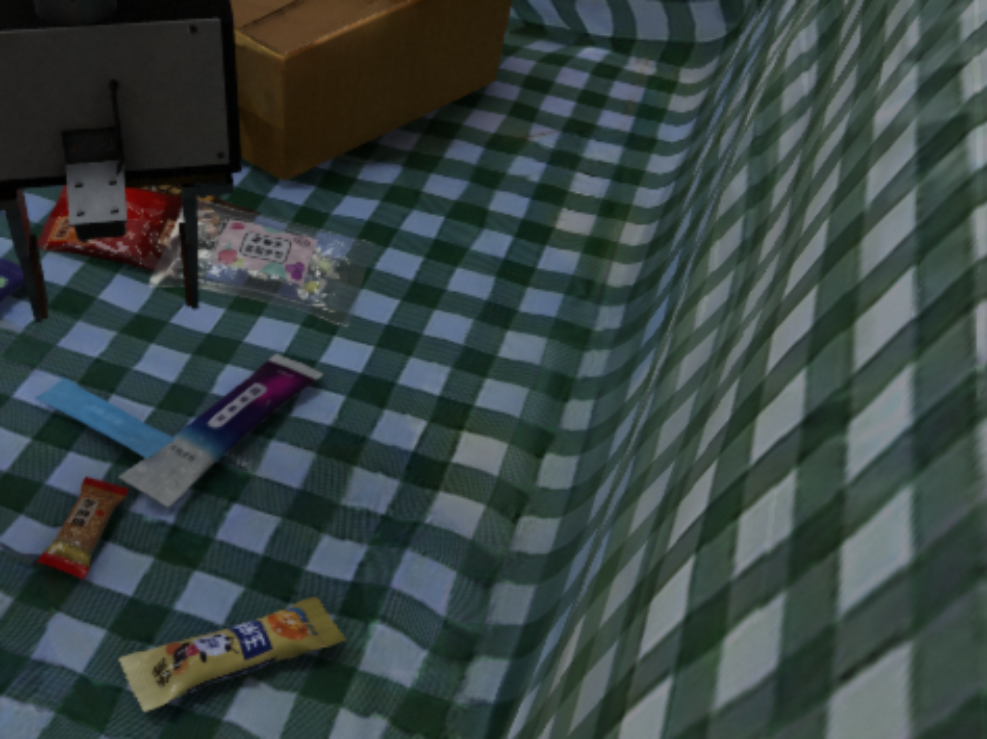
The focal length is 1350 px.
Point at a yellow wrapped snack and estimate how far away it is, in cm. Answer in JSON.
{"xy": [302, 631], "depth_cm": 71.7}
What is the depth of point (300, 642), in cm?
71.0
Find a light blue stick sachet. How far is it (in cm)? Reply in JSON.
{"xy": [150, 442], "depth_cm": 82.1}
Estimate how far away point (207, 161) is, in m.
0.665
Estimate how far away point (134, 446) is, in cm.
81.8
